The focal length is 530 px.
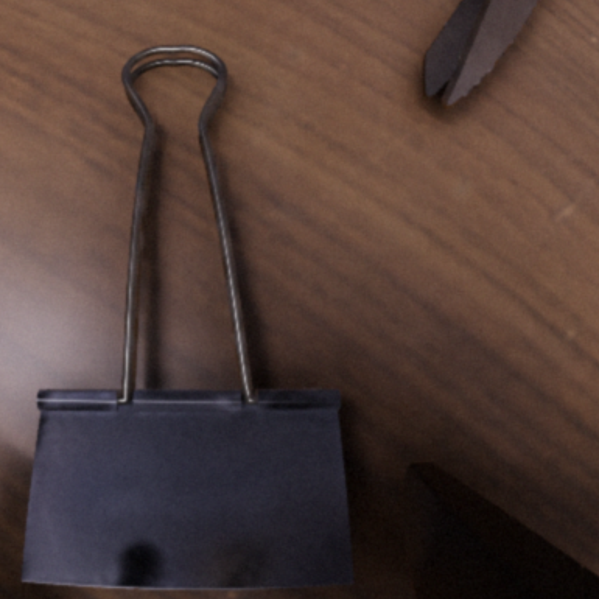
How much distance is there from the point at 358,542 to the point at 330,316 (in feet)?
0.145

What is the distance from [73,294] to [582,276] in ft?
0.361

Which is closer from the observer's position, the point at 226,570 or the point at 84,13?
the point at 226,570

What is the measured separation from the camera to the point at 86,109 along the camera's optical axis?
0.100 meters

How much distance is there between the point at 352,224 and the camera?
10.5cm

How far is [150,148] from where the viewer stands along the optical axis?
9.3cm

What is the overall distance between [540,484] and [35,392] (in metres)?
0.107

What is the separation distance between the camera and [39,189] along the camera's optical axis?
9.6 cm

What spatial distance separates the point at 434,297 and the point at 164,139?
0.062m

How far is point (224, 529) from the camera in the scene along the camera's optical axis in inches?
2.89

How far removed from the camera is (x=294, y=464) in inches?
3.21

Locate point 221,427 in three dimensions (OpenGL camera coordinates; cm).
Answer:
(-1.2, -2.1, -8.3)

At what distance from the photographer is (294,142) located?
0.105 meters

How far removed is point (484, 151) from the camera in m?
0.113

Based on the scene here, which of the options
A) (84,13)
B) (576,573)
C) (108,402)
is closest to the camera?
(576,573)

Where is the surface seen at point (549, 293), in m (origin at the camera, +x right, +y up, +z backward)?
(0.056, 0.003, -0.111)

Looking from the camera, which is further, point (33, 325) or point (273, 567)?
point (33, 325)
